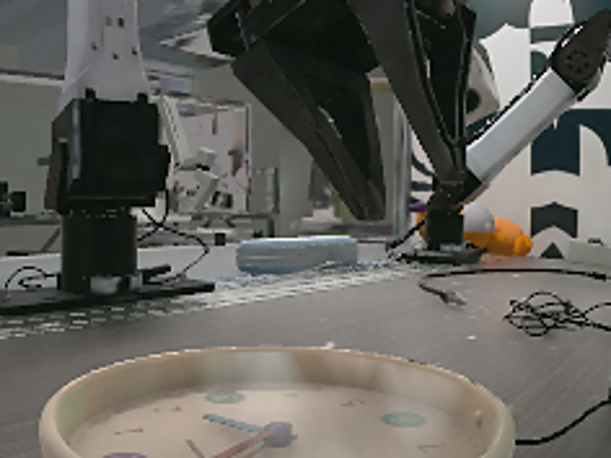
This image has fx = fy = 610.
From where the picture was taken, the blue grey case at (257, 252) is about 73 centimetres away.
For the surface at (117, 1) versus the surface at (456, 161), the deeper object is the surface at (117, 1).
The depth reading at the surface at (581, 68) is 79 centimetres.
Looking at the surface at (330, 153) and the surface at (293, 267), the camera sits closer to the surface at (330, 153).
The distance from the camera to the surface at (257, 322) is 45 centimetres.
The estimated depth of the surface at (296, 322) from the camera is 45 centimetres.
